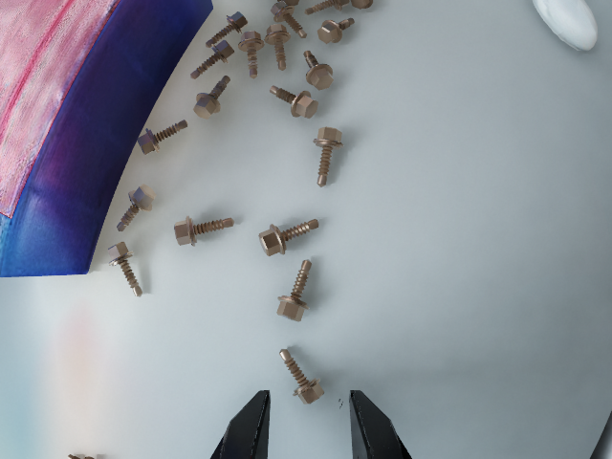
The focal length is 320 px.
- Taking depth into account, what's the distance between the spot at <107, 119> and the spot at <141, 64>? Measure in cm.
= 2.4
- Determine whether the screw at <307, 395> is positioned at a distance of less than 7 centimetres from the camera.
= No
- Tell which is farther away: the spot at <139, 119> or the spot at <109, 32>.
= spot at <139, 119>
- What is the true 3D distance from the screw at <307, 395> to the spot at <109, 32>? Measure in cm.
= 13.4
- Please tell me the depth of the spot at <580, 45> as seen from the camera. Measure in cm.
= 12.0
